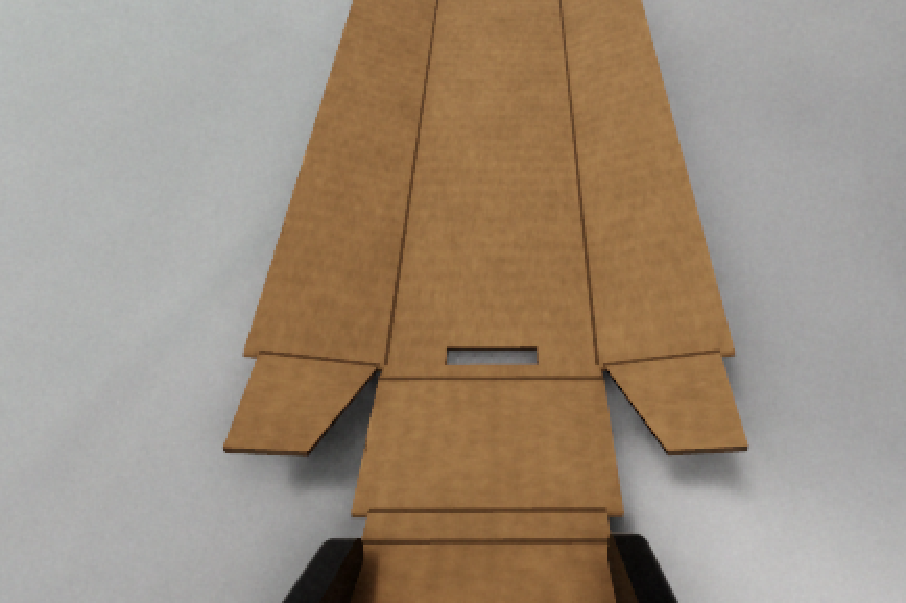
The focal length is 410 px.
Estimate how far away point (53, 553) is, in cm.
8.5
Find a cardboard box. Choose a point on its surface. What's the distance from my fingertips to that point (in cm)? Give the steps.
Where the fingertips would meet: at (486, 572), depth ≈ 7.7 cm
Cardboard box: at (499, 228), depth ≈ 12.1 cm
Ahead = object depth - fingertip depth = 12.1 - 7.7 = 4.4 cm
Right of the fingertips ≈ 0.1 cm
Down from the fingertips ≈ -7.5 cm
Distance = √(ahead² + right² + down²) = √(4.4² + 0.1² + (-7.5)²) = 8.7 cm
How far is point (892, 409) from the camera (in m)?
0.102
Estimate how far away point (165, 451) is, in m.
0.094
